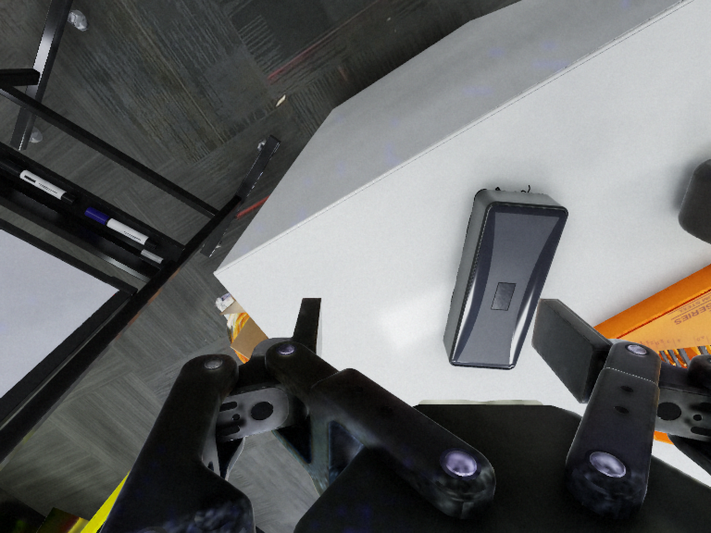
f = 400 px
Question: The dark elongated block at (483, 313) and pixel (233, 133): which of them is farther from the lens?
Answer: Pixel (233, 133)

Question: how far away is pixel (401, 417) from the camera in this shot
I need it in millimetres.
Answer: About 79 mm

Question: Would you say pixel (285, 143) is behind pixel (62, 393), depth-wise, from the camera's view? (Y/N)
Answer: Y

Question: Looking at this photo, is pixel (557, 313) farther from the camera than pixel (362, 195)? (Y/N)
Answer: N

Question: How far into the scene is pixel (304, 247), counting from the camera (millimetres)?
Answer: About 271 mm

Question: Measure the dark elongated block at (483, 313) to pixel (362, 195), straight line. I need it in millimetres.
Answer: About 109 mm

Question: Distance between pixel (304, 247) and pixel (557, 313) please
I need it in millimetres.
Answer: About 171 mm

Question: Distance, pixel (62, 393) to pixel (401, 417) (millimetres)?
Answer: About 603 mm

